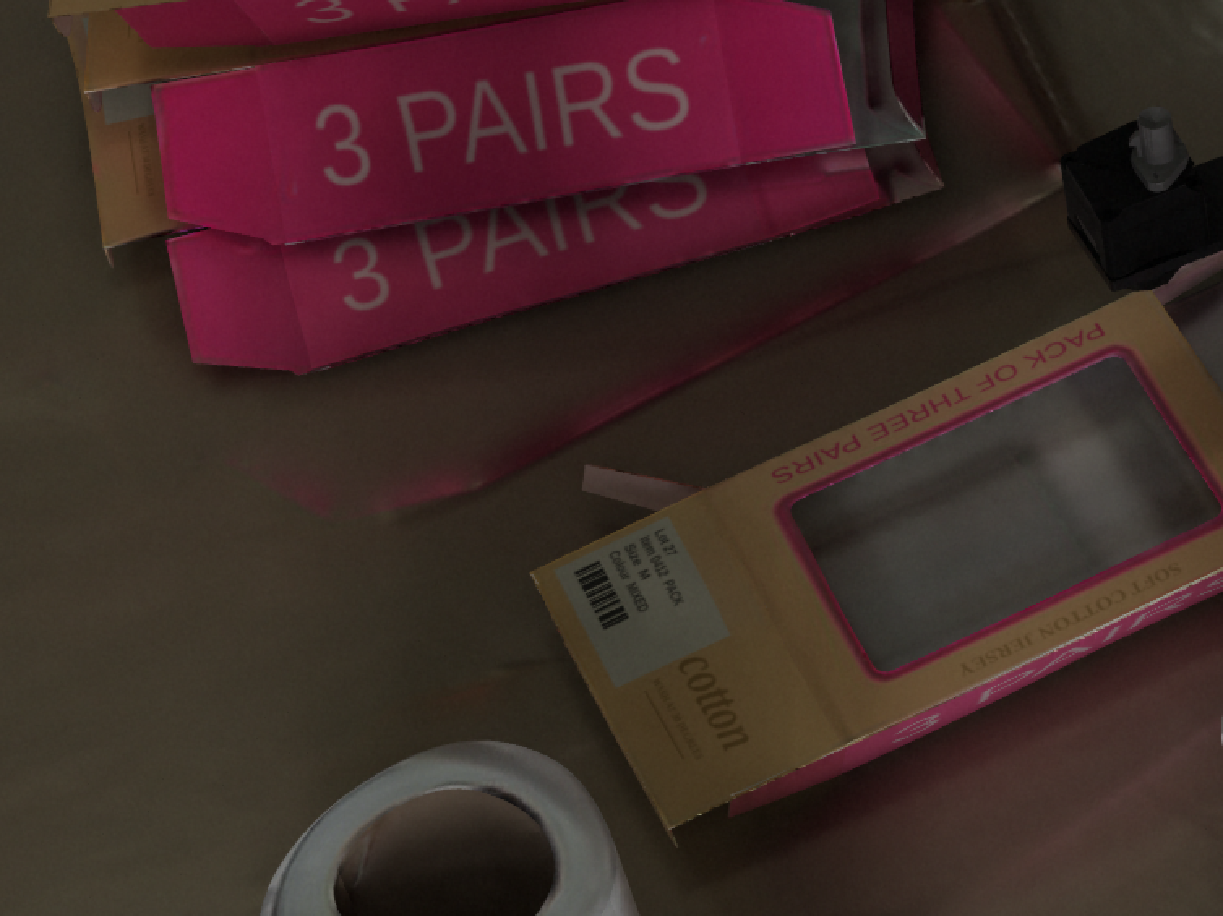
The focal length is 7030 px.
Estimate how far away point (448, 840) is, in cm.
145.8
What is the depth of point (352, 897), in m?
1.45
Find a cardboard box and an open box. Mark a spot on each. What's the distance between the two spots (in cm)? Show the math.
Cardboard box: at (591, 102), depth ≈ 179.2 cm
Open box: at (1168, 482), depth ≈ 166.3 cm
Gap in the image plane ≈ 16.4 cm
Depth gap = 179.2 - 166.3 = 12.9 cm
Distance = √(gap in the image plane² + depth gap²) = √(16.4² + 12.9²) = 20.9 cm
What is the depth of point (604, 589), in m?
1.68
